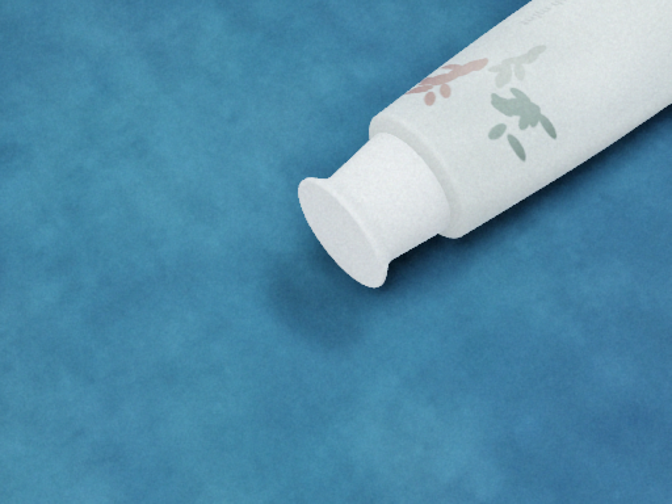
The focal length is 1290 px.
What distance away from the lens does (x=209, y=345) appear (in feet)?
0.989

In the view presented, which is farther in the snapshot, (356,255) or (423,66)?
(423,66)

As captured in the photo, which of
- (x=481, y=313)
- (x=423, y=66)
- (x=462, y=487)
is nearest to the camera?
(x=462, y=487)

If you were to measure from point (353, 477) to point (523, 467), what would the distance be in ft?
0.122

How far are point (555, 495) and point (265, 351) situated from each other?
0.241 feet

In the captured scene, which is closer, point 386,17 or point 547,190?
point 547,190

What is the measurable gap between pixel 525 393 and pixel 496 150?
0.055 meters

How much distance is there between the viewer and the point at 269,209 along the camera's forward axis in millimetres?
320

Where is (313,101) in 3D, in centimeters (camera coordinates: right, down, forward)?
(-0.6, -3.9, 33.6)

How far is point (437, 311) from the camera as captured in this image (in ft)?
0.996

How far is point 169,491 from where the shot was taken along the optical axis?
28.4cm

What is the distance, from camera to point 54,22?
0.353 meters

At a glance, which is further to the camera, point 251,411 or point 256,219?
point 256,219

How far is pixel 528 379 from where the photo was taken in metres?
0.294

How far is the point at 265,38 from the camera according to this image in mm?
347

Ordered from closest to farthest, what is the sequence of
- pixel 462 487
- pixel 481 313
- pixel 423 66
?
pixel 462 487, pixel 481 313, pixel 423 66

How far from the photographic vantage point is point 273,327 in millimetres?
303

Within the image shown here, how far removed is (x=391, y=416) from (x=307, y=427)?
0.019 m

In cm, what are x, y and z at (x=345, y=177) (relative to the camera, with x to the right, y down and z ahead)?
(0.2, -1.7, 29.0)

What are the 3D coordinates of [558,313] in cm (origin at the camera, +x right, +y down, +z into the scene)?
(5.2, 1.4, 30.2)

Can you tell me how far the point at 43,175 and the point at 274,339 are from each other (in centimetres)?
7.6

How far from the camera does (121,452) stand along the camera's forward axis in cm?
28.9
